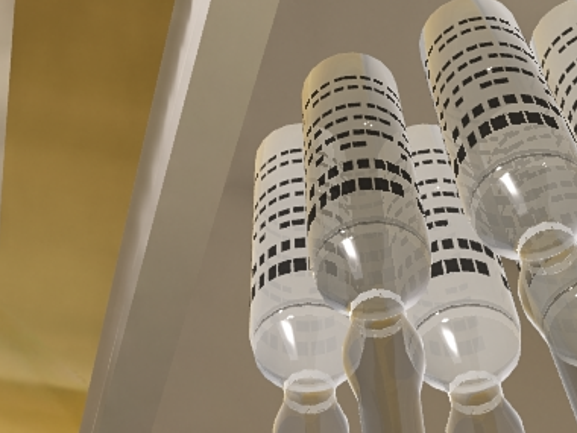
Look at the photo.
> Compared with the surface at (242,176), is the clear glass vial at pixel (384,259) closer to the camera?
yes
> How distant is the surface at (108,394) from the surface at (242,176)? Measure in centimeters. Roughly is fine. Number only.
14
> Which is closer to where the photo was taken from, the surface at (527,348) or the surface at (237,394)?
surface at (237,394)
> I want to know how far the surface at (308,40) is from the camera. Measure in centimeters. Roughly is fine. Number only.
17
